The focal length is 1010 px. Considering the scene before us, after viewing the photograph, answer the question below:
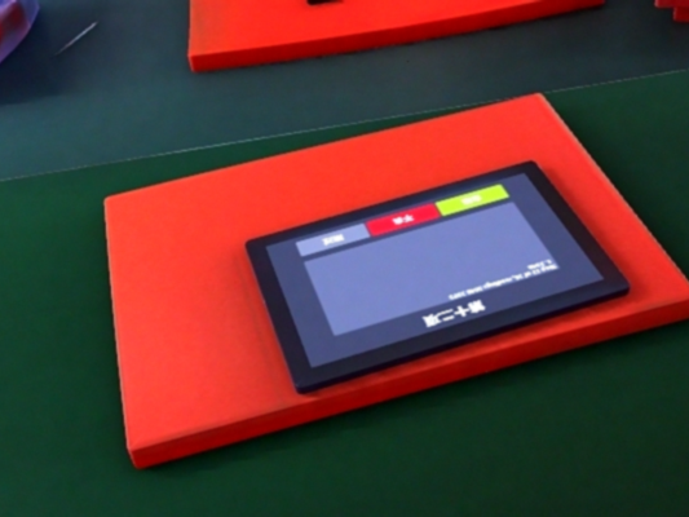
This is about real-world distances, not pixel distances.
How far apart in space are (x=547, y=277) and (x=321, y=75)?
39.2 centimetres

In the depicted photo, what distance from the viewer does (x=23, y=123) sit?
101.6 cm

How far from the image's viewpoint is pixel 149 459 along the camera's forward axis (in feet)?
2.203

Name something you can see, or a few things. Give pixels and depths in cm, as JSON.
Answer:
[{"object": "tablet", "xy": [449, 251], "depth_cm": 75.6}]

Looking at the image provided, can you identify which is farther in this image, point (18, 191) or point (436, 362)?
point (18, 191)

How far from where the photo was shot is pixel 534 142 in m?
0.858

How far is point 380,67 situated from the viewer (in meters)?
1.015

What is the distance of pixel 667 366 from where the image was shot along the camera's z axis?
2.262ft

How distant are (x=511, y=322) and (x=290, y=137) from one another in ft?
1.104

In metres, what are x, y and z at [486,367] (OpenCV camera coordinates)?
(0.099, 0.076, 0.700)

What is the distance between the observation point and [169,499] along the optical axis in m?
0.655

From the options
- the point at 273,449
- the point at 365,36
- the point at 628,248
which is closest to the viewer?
the point at 273,449

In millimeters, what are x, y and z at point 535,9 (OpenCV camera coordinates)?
(198, -257, 1041)

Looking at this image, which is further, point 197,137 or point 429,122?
point 197,137

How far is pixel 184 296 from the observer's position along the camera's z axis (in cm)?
76.7

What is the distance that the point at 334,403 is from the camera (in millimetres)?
683

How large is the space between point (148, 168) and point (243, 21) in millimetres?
235

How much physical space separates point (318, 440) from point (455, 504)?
105 mm
